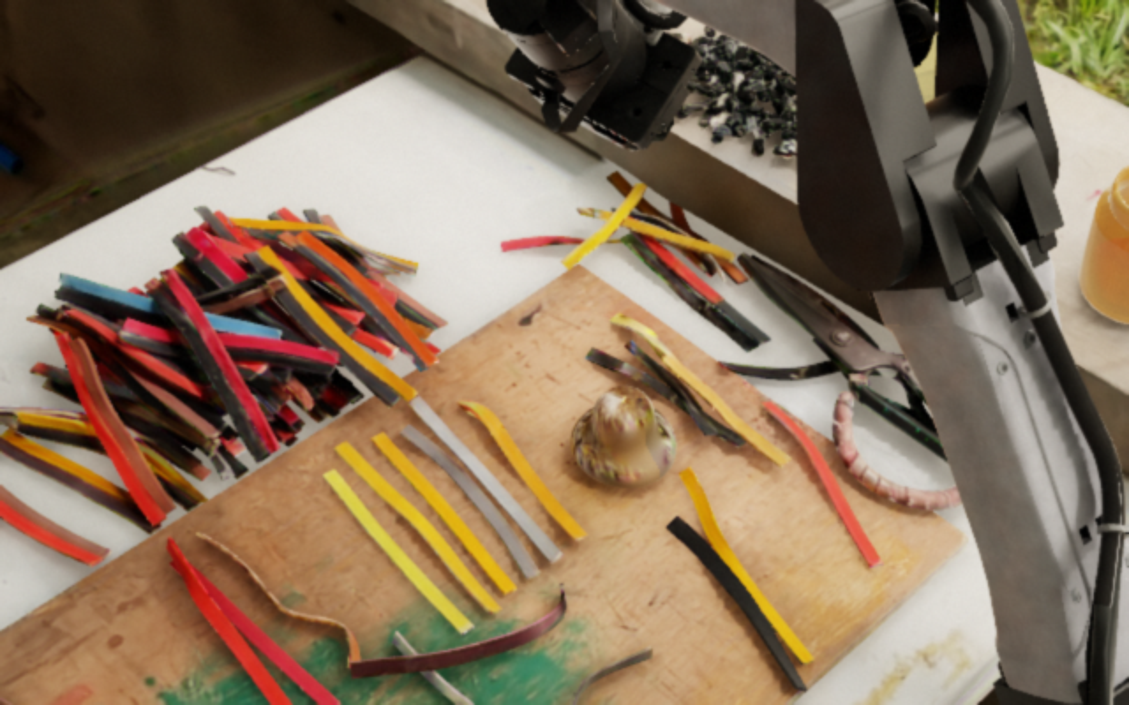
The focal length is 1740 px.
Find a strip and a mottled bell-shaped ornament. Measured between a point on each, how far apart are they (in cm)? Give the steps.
Strip: at (189, 388), depth ~ 103.8 cm
Mottled bell-shaped ornament: at (639, 439), depth ~ 101.2 cm
Difference in the image plane ~ 26.8 cm
Depth difference = 103.8 - 101.2 = 2.6 cm
Distance = sqrt(difference in the image plane**2 + depth difference**2) = sqrt(26.8**2 + 2.6**2) = 26.9 cm
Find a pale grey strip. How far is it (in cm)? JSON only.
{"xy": [478, 467], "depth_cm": 102.9}
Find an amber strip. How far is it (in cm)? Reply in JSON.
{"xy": [510, 446], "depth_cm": 103.5}
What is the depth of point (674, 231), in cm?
118.1
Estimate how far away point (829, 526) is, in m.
1.01
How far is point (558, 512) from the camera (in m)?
1.01
